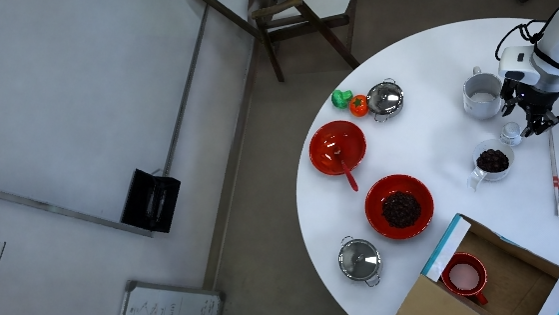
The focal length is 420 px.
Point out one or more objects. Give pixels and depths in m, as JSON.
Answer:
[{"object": "silver cookware", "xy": [387, 98], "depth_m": 1.179}, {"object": "red bowl", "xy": [373, 195], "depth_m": 1.115}, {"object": "clear cup", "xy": [474, 181], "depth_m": 1.015}]

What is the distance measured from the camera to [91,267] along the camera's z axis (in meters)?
1.385

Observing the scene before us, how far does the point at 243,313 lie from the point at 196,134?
85.6 cm

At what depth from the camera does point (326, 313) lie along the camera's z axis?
1822 mm

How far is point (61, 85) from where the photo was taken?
124.5 centimetres

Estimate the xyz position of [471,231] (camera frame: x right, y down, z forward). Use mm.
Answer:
(448, 172, 1030)

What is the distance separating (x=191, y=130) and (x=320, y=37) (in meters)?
0.924

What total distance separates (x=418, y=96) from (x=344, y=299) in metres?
0.582

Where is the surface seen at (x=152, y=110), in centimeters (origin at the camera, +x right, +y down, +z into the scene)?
(-50.2, -18.5, 161.7)

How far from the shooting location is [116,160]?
4.780 feet

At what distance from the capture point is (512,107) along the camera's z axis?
0.985 meters

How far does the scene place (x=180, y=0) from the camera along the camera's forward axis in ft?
5.756

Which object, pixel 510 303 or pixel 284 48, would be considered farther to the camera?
pixel 284 48

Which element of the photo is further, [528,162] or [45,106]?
[45,106]

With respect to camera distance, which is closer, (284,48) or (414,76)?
(414,76)

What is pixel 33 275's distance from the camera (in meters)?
1.194

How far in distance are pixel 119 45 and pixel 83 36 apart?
0.155 m

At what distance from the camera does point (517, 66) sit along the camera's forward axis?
2.711ft
